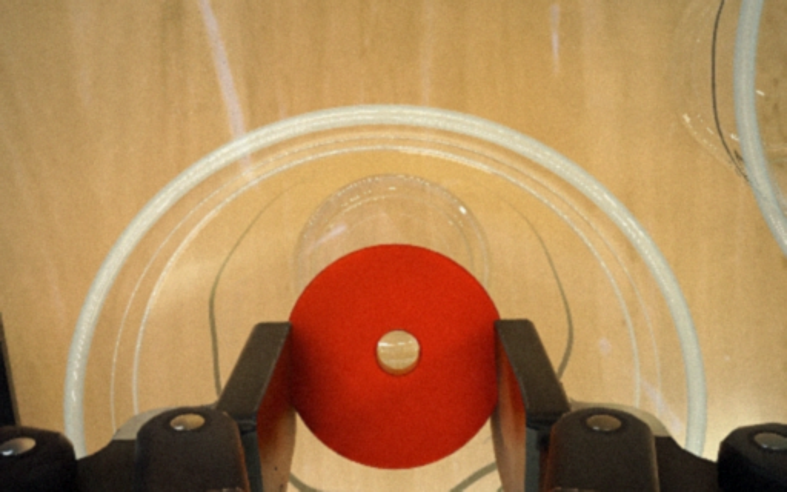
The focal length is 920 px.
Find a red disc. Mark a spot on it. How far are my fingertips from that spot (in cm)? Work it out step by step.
Where the fingertips would meet: pixel (395, 371), depth ≈ 15.7 cm
Red disc: pixel (431, 389), depth ≈ 14.9 cm
Ahead = object depth - fingertip depth = 14.9 - 15.7 = -0.8 cm
Right of the fingertips ≈ 0.6 cm
Down from the fingertips ≈ 0.2 cm
Straight-line distance = √(ahead² + right² + down²) = √((-0.8)² + 0.6² + 0.2²) = 1.0 cm
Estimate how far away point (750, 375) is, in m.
0.245
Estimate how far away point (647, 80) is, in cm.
23.1
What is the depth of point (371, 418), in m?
0.149
